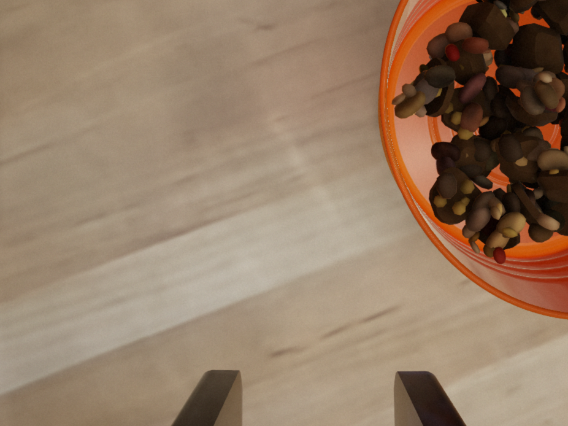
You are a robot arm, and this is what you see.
how should the end effector move to reach the point at x=532, y=178, relative to itself
a: left by 6.9 centimeters; down by 4.4 centimeters; forward by 10.1 centimeters
b: right by 6.9 centimeters; up by 4.4 centimeters; forward by 10.1 centimeters
c: right by 6.9 centimeters; down by 4.4 centimeters; forward by 10.1 centimeters
d: left by 6.9 centimeters; up by 4.4 centimeters; forward by 10.1 centimeters

b: right by 6.9 centimeters; up by 4.4 centimeters; forward by 10.1 centimeters

How far forward must the end effector still travel before its fingertips come level with the point at x=494, y=392?
a: 7.0 centimeters
b: 11.5 centimeters

b: 11.5 centimeters

Left/right offset of the point at x=475, y=368 with respect to the end effector?
a: left by 5.4 centimeters
b: right by 5.4 centimeters

b: right by 5.4 centimeters

I want to know how far the point at x=475, y=368 is from the camera.
a: 51.5 centimeters
b: 225.4 centimeters
c: 24.6 centimeters
d: 107.7 centimeters

c: 24.6 centimeters

In image terms, is the point at x=494, y=392 left of the end effector?
a: Yes
b: No

b: No

